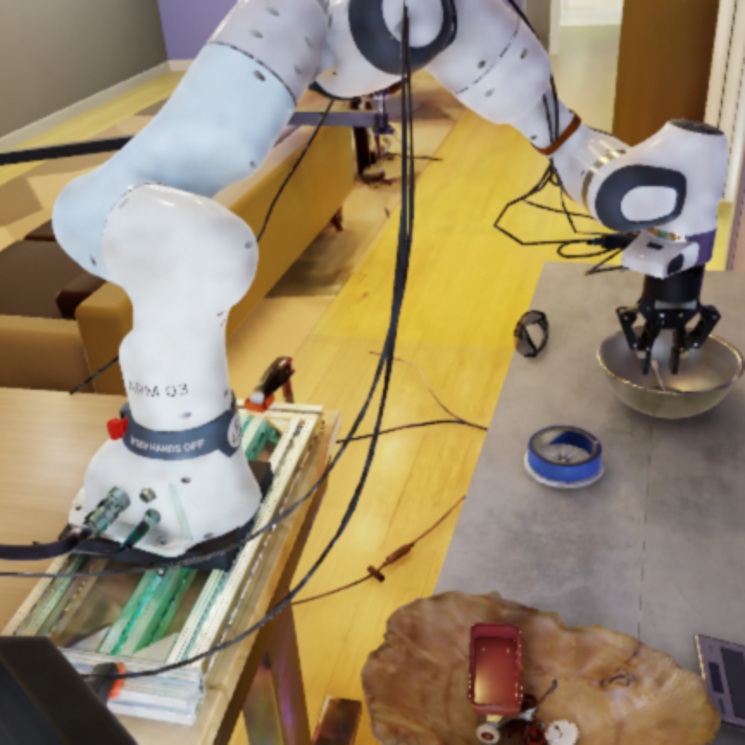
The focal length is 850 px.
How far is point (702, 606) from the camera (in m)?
0.922
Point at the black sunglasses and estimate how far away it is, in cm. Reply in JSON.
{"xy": [537, 316], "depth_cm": 149.2}
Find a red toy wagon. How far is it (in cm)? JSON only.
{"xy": [492, 651], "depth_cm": 84.5}
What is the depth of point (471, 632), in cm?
84.7
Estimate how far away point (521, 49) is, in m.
0.944
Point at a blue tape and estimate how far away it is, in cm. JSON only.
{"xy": [569, 437], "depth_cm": 117.0}
